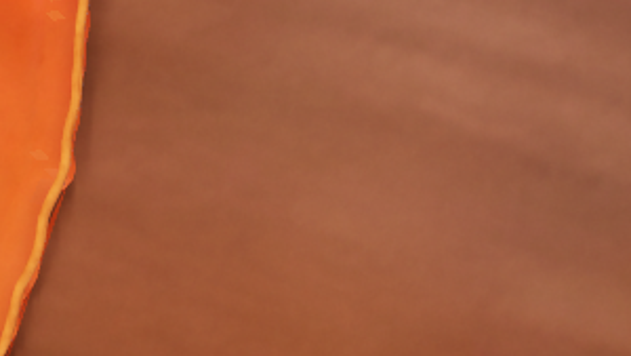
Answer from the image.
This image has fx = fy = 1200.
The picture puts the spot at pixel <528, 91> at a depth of one hundred eighty-two millimetres.
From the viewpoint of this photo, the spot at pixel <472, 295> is one hundred seventy-five millimetres away.
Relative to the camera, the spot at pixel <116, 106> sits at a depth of one hundred seventy-nine millimetres.
